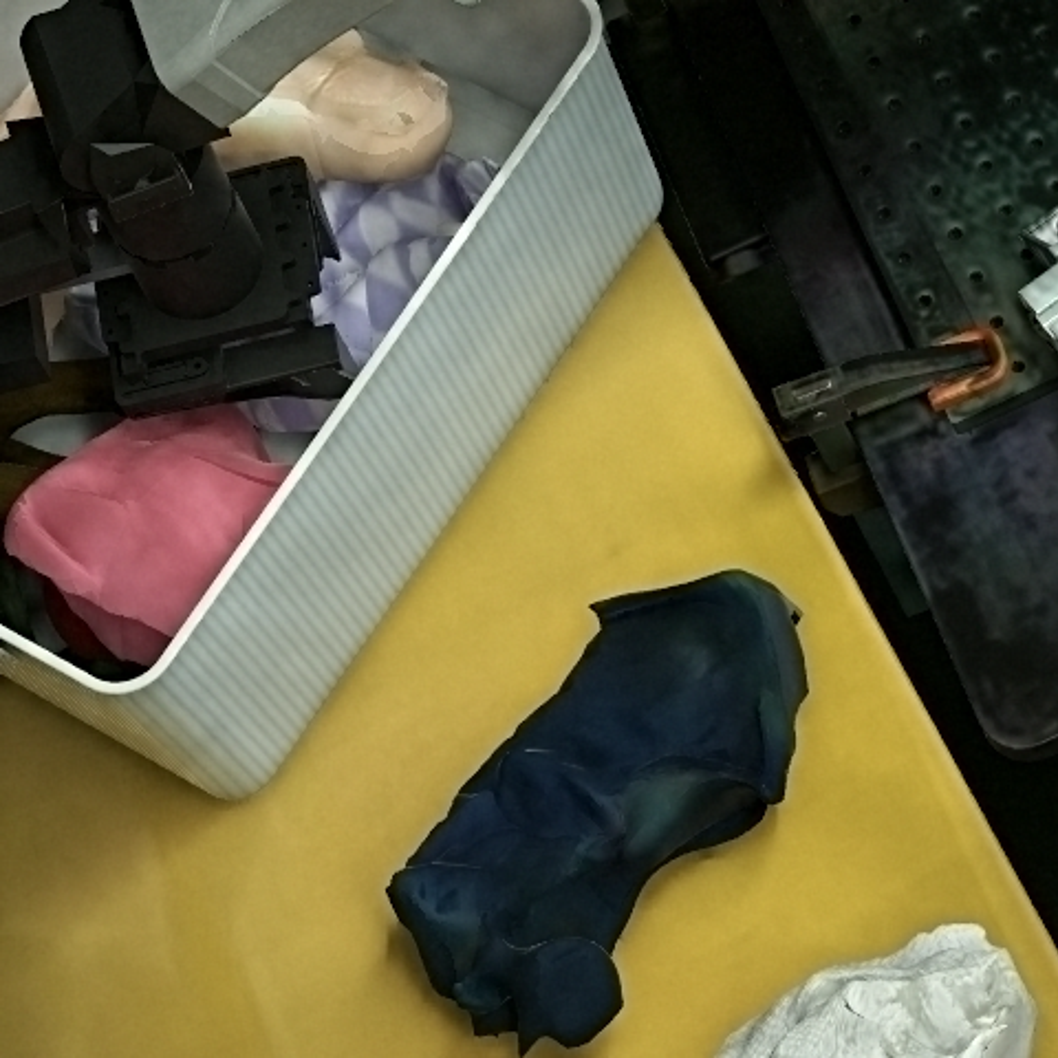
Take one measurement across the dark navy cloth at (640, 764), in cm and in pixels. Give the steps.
Real size ~ 23.1 cm
Edges: (464, 1009), (771, 584)
Size in pixels = sqrt((771 - 464)**2 + (1009 - 584)**2) = 524 px
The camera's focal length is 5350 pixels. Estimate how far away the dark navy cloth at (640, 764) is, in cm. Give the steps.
Distance from the camera = focal length * real size / size in pixels = 5350 * 23.1 / 524 = 235.8 cm
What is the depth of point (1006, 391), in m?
2.403
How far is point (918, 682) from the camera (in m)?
3.215
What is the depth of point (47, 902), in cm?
243.7
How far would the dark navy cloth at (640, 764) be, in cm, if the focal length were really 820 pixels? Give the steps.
Distance from the camera = focal length * real size / size in pixels = 820 * 23.1 / 524 = 36.1 cm
